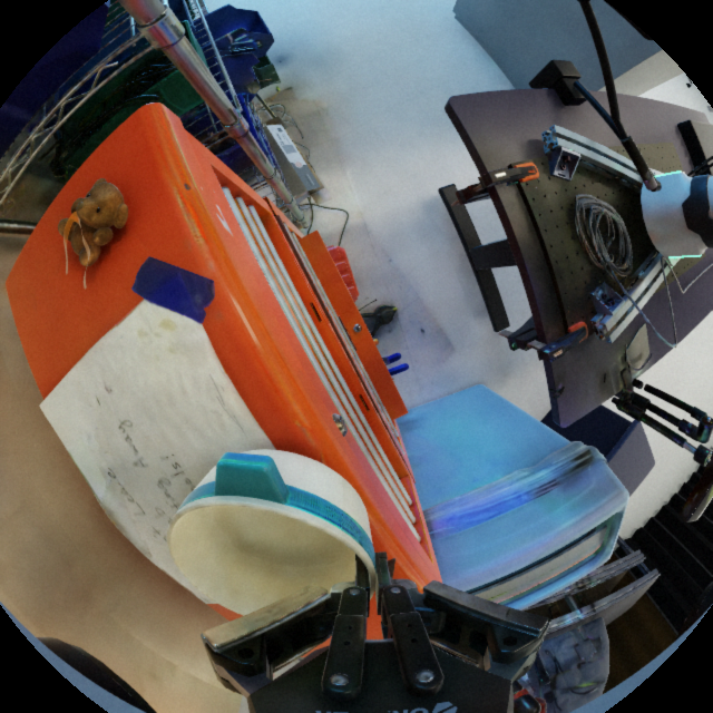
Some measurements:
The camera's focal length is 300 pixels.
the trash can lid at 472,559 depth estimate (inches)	17
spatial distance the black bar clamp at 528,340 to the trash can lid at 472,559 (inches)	16
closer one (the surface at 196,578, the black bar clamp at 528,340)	surface at 196,578
